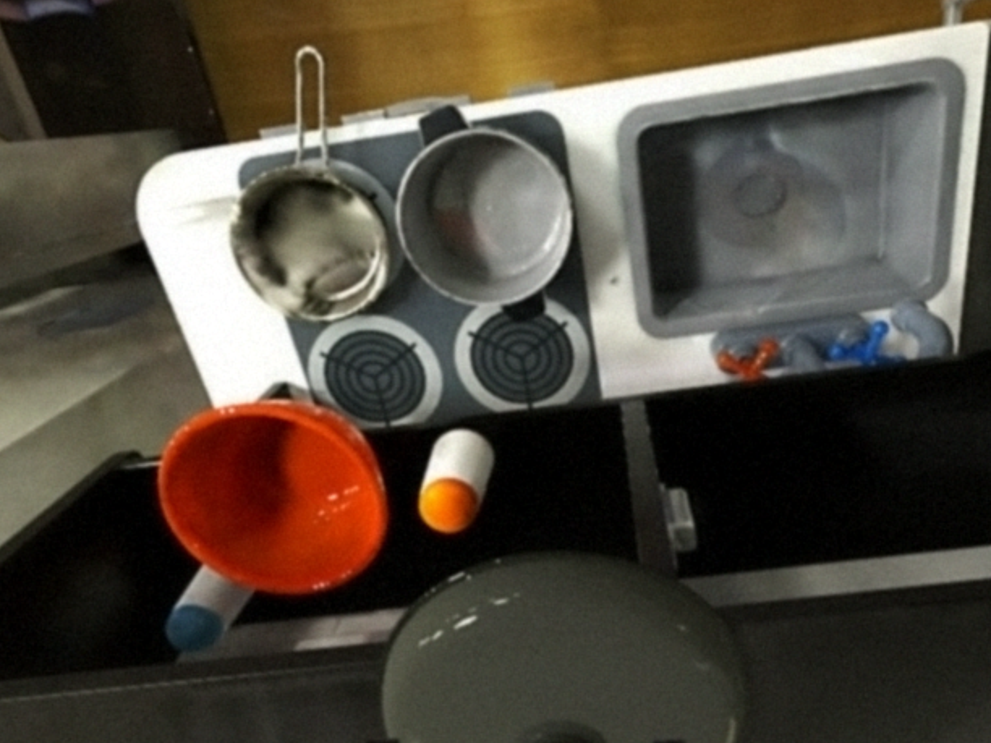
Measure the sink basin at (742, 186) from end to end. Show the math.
Real size ≈ 25.7 cm
Endpoints: (625, 222), (958, 176)
Size in the image = √((958 - 625)² + (222 - 176)²) = 336 px
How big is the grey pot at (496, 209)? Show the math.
Real size ≈ 12.5 cm
Endpoints: (402, 181), (568, 247)
Size in the image = √((568 - 402)² + (247 - 181)²) = 179 px
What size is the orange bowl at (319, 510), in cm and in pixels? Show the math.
Real size ≈ 11.0 cm
Endpoints: (160, 496), (384, 496)
Size in the image = 384 - 160 = 224 px
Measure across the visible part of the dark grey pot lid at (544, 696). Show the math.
Real size ≈ 11.2 cm
Endpoints: (378, 696), (747, 696)
Size in the image = 747 - 378 = 369 px
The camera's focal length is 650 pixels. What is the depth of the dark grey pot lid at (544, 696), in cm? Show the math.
Depth = focal length · real size / size in the image = 650 · 11.2 / 369 = 19.7 cm
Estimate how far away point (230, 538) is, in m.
0.346
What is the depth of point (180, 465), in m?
0.318
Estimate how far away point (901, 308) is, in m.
0.434
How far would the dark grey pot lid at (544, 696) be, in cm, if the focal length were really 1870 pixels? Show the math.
Depth = focal length · real size / size in the image = 1870 · 11.2 / 369 = 56.8 cm
